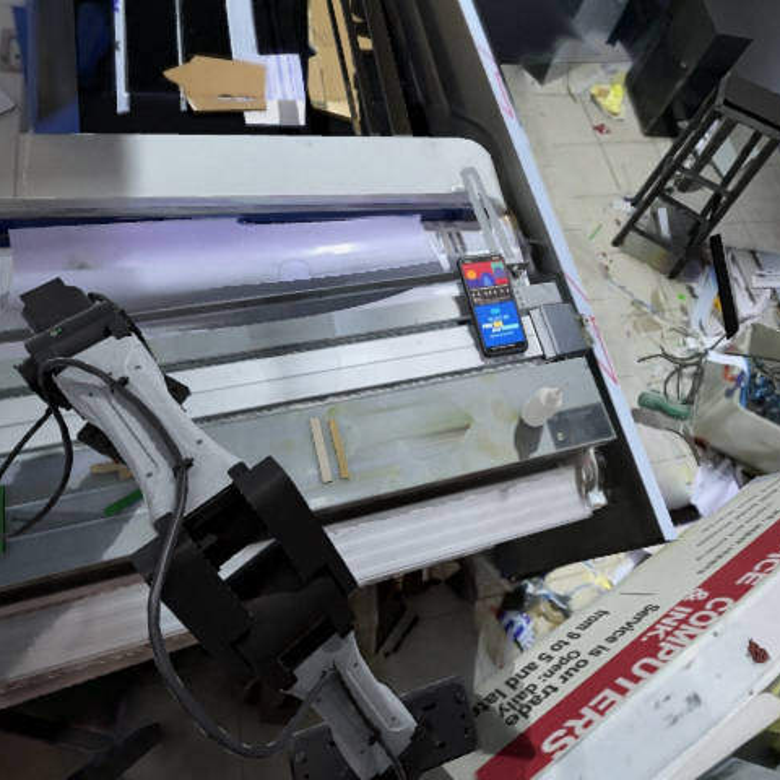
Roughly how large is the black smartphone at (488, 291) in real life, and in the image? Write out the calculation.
Actual size ≈ 16.5 cm
Edge pixels: (478, 255), (507, 355)
Size in the image = sqrt((507 - 478)^2 + (355 - 255)^2) = 104 px
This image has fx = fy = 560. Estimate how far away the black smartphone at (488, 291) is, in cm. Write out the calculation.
Depth = focal length * actual size / size in the image = 560 * 16.5 / 104 = 88.8 cm
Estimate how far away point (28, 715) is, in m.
1.342
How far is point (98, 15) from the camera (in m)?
1.360
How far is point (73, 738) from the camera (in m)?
1.268
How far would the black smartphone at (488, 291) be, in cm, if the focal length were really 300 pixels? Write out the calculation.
Depth = focal length * actual size / size in the image = 300 * 16.5 / 104 = 47.6 cm
